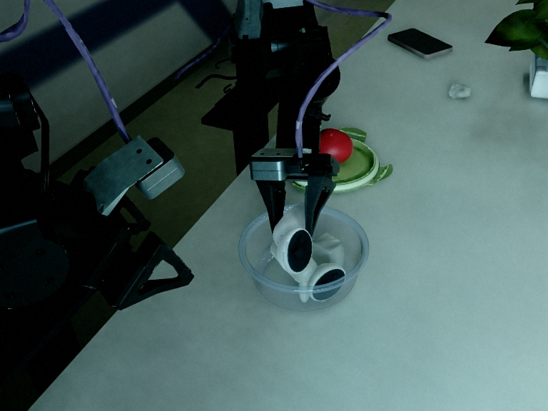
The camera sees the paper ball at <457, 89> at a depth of 118.7cm.
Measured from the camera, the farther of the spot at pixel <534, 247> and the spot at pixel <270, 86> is the spot at pixel <270, 86>.
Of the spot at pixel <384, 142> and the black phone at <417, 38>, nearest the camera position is the spot at pixel <384, 142>.
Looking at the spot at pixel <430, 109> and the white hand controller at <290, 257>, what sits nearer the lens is the white hand controller at <290, 257>.
